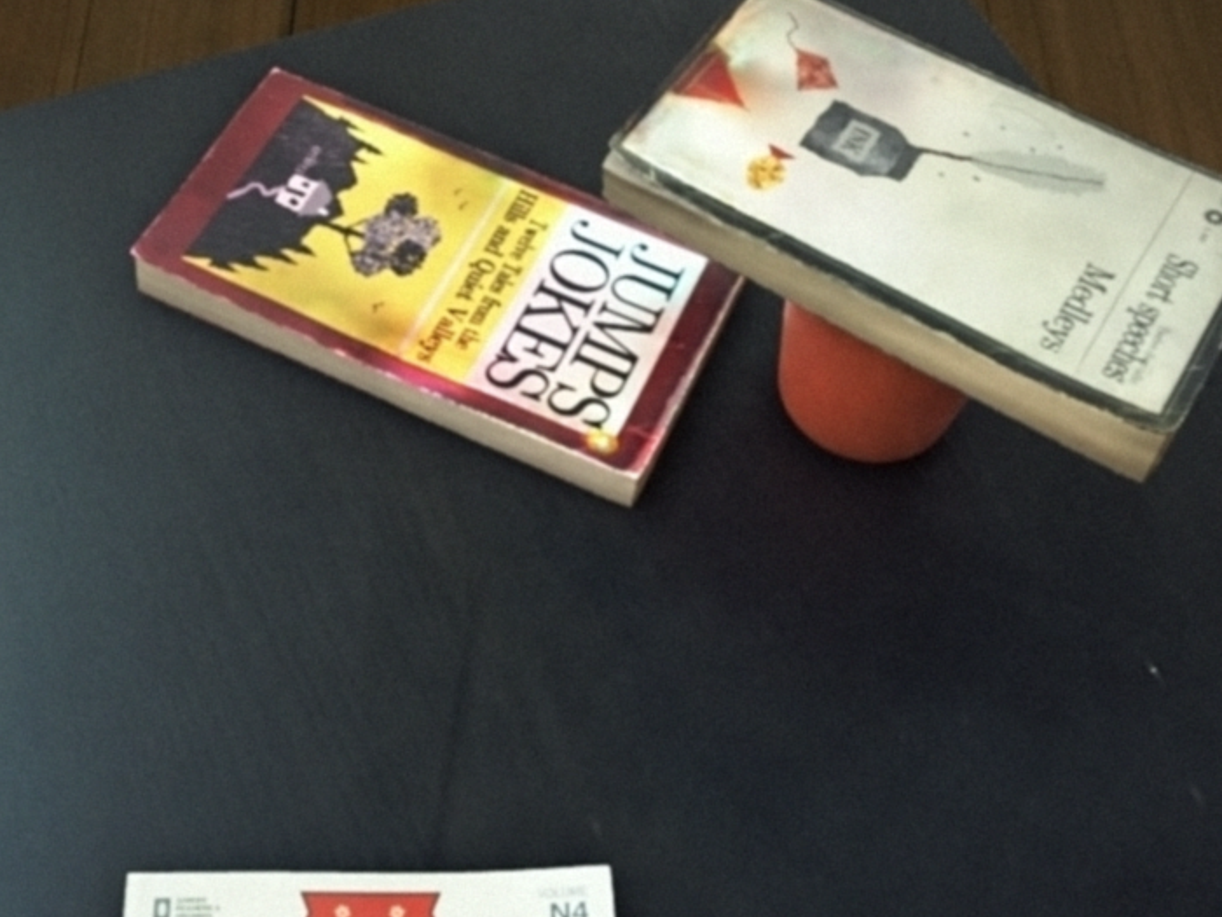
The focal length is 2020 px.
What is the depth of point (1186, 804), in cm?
58.9
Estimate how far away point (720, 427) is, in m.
0.664
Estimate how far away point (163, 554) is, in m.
0.629
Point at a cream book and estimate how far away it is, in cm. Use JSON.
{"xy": [1090, 220], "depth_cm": 58.9}
